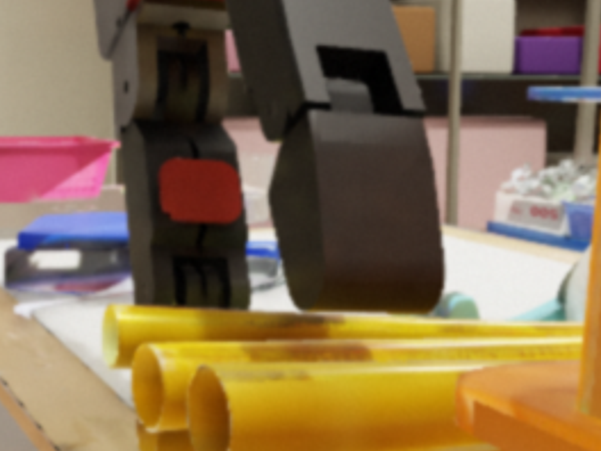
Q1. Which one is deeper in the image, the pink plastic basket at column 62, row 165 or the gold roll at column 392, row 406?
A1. The pink plastic basket sits farther back.

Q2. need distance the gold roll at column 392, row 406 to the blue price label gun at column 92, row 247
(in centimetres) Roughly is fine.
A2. Somewhere around 51 centimeters.

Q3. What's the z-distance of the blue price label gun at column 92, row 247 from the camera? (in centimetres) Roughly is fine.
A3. About 80 centimeters from the camera.

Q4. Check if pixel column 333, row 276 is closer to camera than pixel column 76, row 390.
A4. Yes

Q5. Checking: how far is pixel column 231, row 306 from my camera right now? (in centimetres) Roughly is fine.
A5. 47 centimeters.

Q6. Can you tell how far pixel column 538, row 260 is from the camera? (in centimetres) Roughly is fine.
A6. Approximately 105 centimeters.

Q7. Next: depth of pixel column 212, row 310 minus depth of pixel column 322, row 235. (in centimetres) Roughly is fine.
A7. Close to 6 centimeters.

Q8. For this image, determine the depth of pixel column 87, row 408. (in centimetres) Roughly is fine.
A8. Looks like 54 centimeters.

